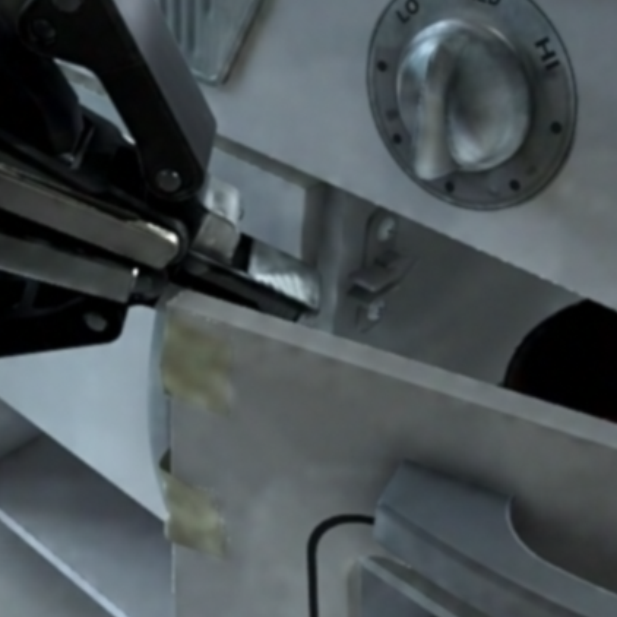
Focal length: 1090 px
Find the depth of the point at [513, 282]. 44.5 cm
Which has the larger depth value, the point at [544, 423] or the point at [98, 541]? the point at [98, 541]
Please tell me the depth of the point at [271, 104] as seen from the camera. 31.2 cm
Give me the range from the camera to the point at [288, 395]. 26.1 cm
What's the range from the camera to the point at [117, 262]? 26.7 cm
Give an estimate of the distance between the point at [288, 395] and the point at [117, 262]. 5.4 cm
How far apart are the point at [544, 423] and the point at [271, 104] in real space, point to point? 12.8 cm
